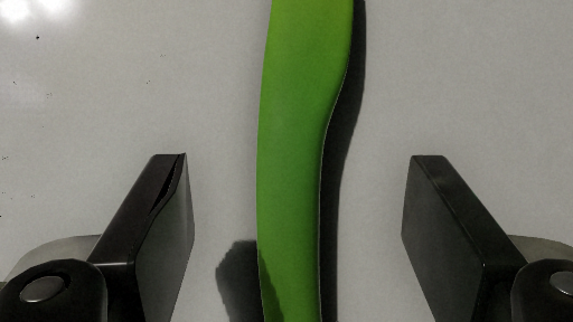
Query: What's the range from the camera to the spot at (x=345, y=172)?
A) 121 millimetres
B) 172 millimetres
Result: A)
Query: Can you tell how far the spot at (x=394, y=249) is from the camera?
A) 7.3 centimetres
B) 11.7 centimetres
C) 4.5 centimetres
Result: B)
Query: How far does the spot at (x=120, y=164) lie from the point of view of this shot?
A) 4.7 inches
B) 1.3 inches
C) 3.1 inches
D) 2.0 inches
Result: A)
